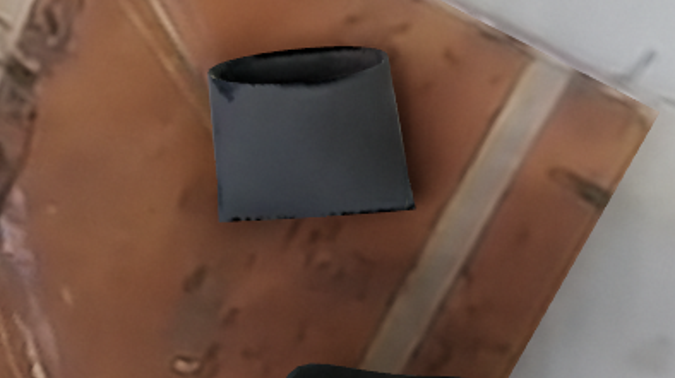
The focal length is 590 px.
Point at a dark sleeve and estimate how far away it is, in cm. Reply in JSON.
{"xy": [334, 153], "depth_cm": 11.3}
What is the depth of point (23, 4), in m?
0.12
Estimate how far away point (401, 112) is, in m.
0.13
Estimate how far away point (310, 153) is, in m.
0.11
